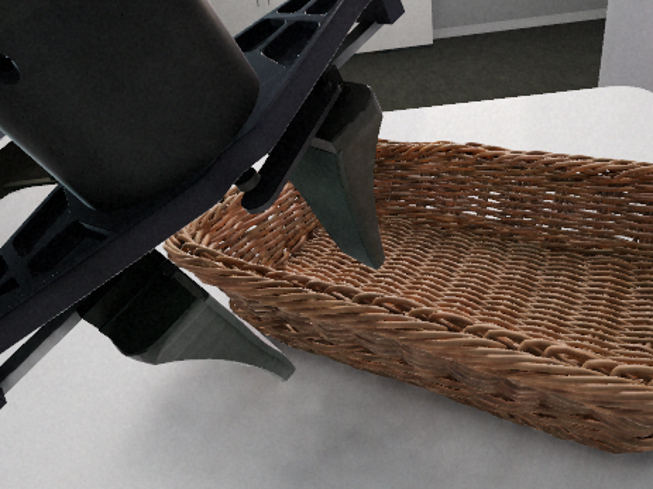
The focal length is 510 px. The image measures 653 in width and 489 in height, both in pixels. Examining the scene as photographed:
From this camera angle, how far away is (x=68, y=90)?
101mm

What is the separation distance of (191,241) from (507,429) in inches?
7.37

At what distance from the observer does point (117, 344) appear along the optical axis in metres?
0.133

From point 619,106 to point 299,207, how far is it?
17.32 inches

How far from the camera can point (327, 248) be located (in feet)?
1.221

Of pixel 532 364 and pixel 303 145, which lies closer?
pixel 303 145

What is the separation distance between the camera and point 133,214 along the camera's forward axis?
0.120 meters

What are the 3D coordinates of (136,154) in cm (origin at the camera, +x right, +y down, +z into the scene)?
(-4.1, -2.0, 11.2)

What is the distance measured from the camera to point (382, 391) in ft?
0.879

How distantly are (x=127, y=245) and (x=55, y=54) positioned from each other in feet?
0.138

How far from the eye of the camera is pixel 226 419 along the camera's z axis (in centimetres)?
26.8

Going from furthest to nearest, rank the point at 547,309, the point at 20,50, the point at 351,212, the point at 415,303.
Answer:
1. the point at 547,309
2. the point at 415,303
3. the point at 351,212
4. the point at 20,50

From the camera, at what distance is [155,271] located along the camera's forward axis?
0.463ft

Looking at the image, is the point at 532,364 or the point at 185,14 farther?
the point at 532,364

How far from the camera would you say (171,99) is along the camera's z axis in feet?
0.359

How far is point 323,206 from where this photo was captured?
0.187 m

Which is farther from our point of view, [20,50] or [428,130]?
[428,130]

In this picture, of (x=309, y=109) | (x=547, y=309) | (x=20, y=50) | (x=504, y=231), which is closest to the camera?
(x=20, y=50)

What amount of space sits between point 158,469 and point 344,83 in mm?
199

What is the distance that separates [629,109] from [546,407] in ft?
1.606

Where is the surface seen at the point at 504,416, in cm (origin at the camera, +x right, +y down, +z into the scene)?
(8.3, 8.0, 23.7)

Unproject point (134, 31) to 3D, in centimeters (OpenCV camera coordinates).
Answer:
(-3.7, -4.1, 10.1)

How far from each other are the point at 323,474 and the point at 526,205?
0.709ft
